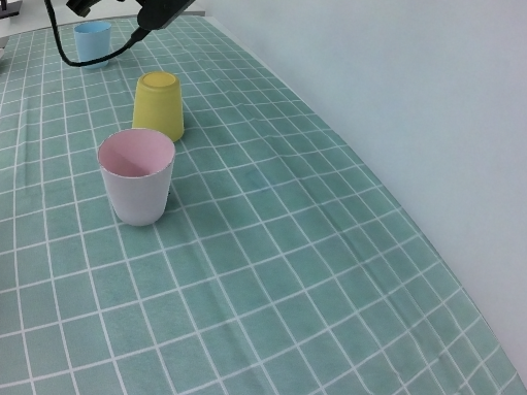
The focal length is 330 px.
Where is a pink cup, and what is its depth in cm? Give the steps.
Position in the image: (140, 161)
Endpoints: (123, 221), (141, 128)
Size in the image = sqrt((141 - 123)^2 + (221 - 128)^2) = 95 px
True size: about 9.9 cm
Distance from the camera = focal length * true size / size in the image = 330 * 9.9 / 95 = 34.4 cm
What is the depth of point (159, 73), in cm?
41.7
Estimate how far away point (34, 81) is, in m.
0.53
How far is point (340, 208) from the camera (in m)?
0.41
